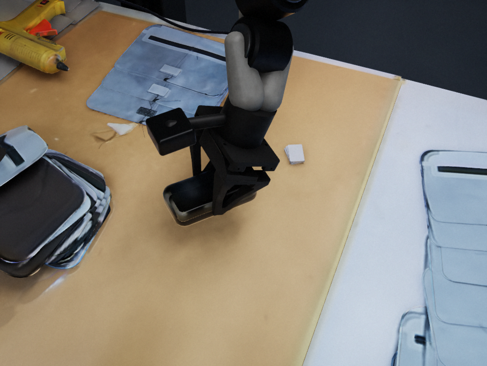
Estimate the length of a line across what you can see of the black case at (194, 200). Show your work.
Real size ≈ 5.6 cm
Edges: (187, 178), (202, 220)
Apparent size = √((202 − 187)² + (220 − 178)²) = 45 px
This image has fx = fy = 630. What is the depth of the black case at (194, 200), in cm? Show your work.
Distance = focal length × real size / apparent size = 630 × 5.6 / 45 = 78.4 cm
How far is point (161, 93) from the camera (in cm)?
97.8
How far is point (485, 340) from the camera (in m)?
0.704
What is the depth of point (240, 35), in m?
0.653
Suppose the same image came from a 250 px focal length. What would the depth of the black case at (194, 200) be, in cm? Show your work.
Distance = focal length × real size / apparent size = 250 × 5.6 / 45 = 31.1 cm
